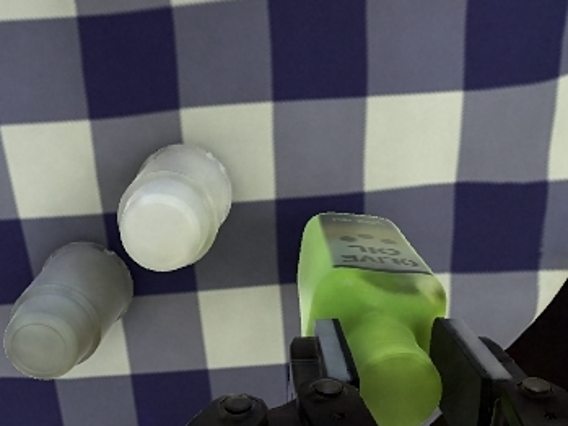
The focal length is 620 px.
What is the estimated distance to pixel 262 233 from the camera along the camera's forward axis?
11.55 inches

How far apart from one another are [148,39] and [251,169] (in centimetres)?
7.1

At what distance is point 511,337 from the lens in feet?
1.014

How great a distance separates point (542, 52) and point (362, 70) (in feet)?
0.249

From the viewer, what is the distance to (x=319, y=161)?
0.286 metres

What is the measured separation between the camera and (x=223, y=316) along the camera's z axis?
30.3cm

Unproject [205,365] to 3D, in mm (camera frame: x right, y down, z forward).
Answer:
(-41, 79, 310)

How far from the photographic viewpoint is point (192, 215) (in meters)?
0.219

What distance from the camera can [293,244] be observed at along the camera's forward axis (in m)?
0.295

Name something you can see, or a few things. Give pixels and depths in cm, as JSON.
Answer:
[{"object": "grey shaker", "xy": [67, 291], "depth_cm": 24.4}, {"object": "white shaker", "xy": [189, 221], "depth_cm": 21.8}]

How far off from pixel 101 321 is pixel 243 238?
7.9 centimetres

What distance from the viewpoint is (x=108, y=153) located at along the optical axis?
0.282 meters

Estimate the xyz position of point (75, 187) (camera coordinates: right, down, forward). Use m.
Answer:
(-0.098, -0.011, 0.285)

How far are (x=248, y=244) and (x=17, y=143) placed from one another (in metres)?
0.116

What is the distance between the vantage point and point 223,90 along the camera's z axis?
0.909ft

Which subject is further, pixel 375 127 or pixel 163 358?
pixel 163 358
